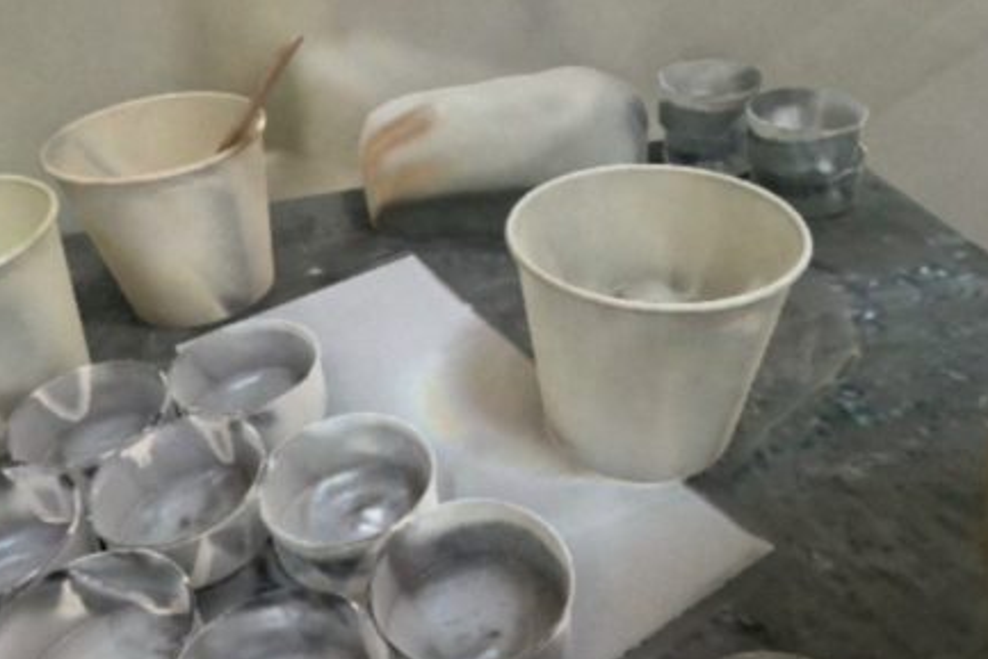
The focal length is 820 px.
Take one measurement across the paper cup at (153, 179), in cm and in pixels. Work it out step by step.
Real size ~ 8.2 cm
Endpoints: (150, 98), (161, 325)
Size in the image = sqrt((161 - 150)**2 + (325 - 98)**2) = 227 px
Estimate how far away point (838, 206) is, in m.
0.308
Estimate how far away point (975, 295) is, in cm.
26.5
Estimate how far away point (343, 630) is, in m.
0.172
